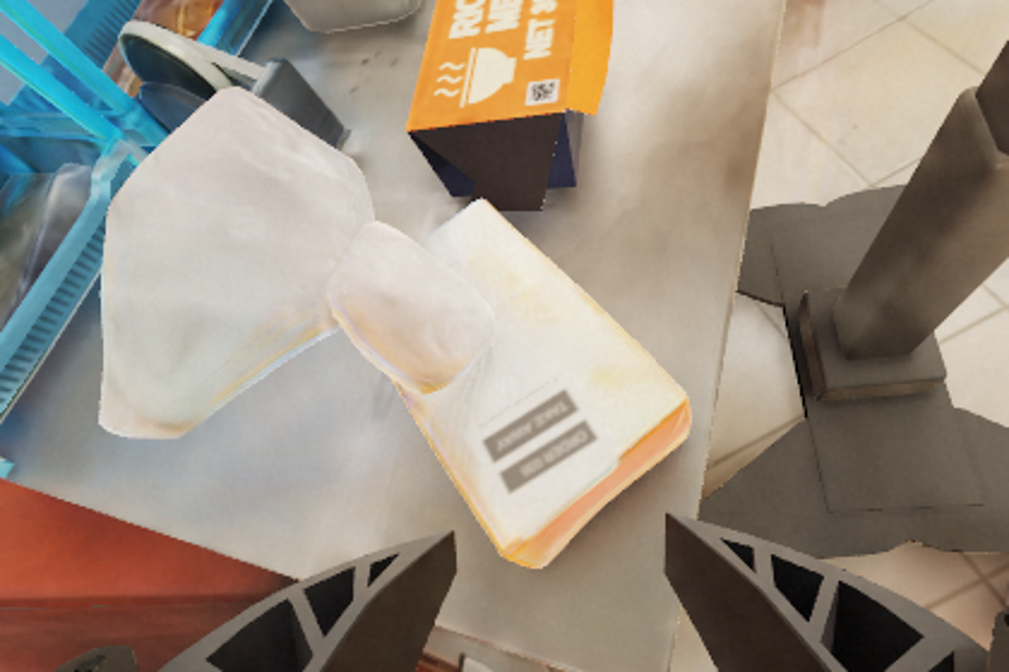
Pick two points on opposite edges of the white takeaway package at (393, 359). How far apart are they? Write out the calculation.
True size ≈ 25.7 cm
Opposite edges: (105, 227), (642, 474)
Size in the image = √((642 - 105)² + (474 - 227)²) = 591 px
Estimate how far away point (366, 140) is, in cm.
44.6
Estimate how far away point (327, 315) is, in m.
0.217
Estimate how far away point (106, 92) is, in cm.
41.4
